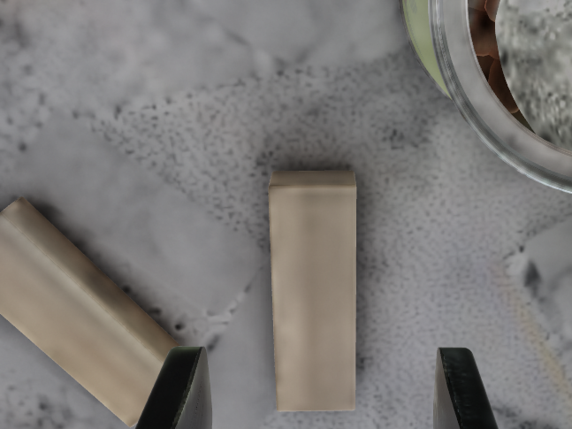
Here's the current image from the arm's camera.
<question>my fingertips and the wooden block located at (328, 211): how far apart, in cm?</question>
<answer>5.9 cm</answer>
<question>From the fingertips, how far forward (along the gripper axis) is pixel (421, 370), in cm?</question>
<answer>7.2 cm</answer>
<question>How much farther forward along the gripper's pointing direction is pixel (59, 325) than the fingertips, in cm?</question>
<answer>5.5 cm</answer>
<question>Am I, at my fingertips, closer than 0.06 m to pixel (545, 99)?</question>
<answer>no</answer>
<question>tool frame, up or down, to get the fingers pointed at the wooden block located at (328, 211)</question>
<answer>up</answer>
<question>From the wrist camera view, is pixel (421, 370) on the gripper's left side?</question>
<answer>no</answer>
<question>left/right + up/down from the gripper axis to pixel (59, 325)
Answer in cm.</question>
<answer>7.9 cm to the left; 2.1 cm down</answer>
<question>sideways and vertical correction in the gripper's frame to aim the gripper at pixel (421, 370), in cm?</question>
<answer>3.2 cm to the right; 4.8 cm down</answer>
